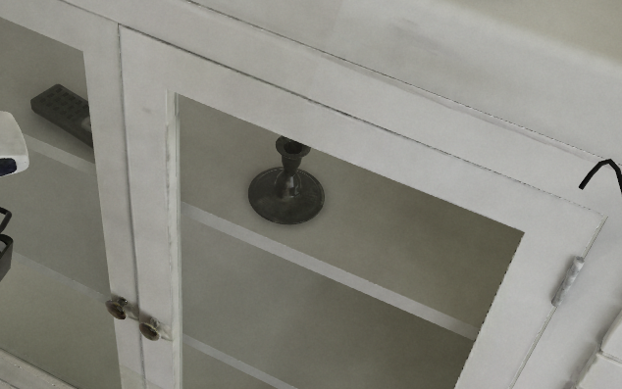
Prompt: Would the point at [158, 279] be farther from the viewpoint than the cabinet at [353, 287]? Return a boolean.
Response: True

Prompt: Let me check the distance from the point at [516, 279] to the cabinet at [353, 287].
Response: Estimated: 208 millimetres.

Prompt: As seen in the photo, which lies farther from the camera: the point at [112, 279] or the point at [498, 308]?
Response: The point at [112, 279] is deeper.

Prompt: Where along the depth axis is the point at [130, 385], counting from the camera?
Response: It's about 1356 millimetres away.

Prompt: Give the depth of the point at [453, 47] relative to the camera.
Response: The camera is 657 millimetres from the point at [453, 47].

